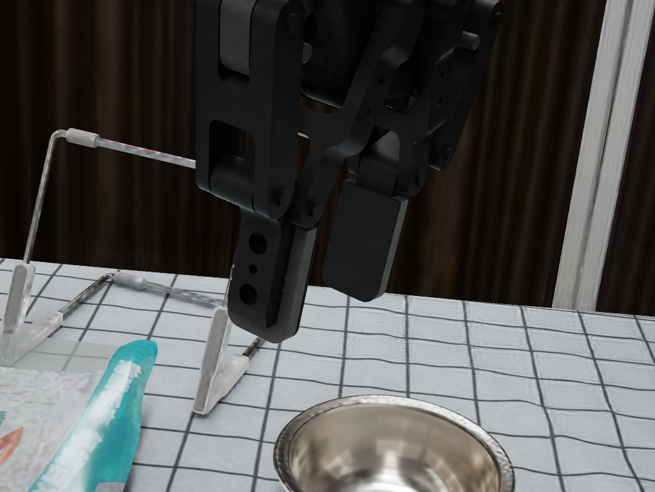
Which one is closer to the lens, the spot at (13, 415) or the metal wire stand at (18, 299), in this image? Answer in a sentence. From the camera's viewpoint, the closer of the spot at (13, 415) and the metal wire stand at (18, 299) is the spot at (13, 415).
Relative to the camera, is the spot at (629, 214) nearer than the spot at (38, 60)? yes
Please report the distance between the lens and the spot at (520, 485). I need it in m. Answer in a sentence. The camera depth at the spot at (520, 485) is 0.649m.
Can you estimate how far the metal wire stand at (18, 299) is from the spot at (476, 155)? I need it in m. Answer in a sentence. Taking depth into account, the spot at (476, 155) and the metal wire stand at (18, 299) are 0.589m apart.
